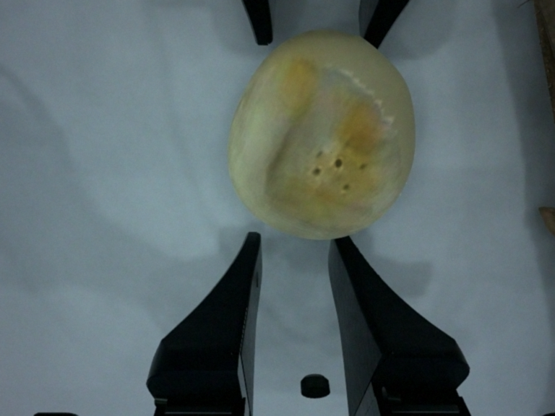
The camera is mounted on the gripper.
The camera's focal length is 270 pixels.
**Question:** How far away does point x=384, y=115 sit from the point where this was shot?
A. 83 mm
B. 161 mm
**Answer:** A

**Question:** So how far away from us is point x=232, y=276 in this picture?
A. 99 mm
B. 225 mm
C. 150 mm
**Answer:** A

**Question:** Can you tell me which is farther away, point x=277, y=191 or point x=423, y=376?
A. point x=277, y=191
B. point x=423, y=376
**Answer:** A

